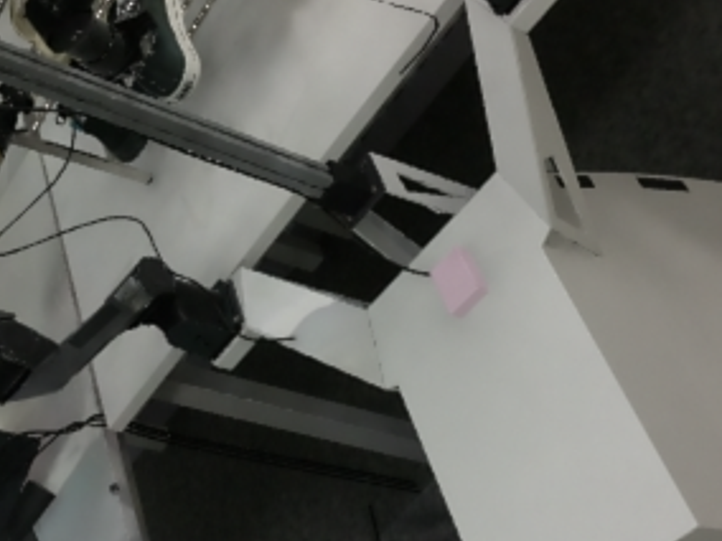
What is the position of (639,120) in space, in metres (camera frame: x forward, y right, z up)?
(2.267, 0.465, 0.252)

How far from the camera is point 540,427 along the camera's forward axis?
1349 mm

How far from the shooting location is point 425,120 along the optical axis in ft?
8.871

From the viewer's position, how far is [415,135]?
8.910ft

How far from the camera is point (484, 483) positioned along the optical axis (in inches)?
54.50

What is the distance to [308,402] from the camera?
2.121 metres

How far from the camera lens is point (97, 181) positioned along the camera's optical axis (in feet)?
7.026

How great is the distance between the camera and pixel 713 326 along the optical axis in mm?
1490

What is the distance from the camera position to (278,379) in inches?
112.39

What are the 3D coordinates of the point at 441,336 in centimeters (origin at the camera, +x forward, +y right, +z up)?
(150.1, 9.2, -8.1)

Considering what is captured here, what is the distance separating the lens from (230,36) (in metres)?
1.905
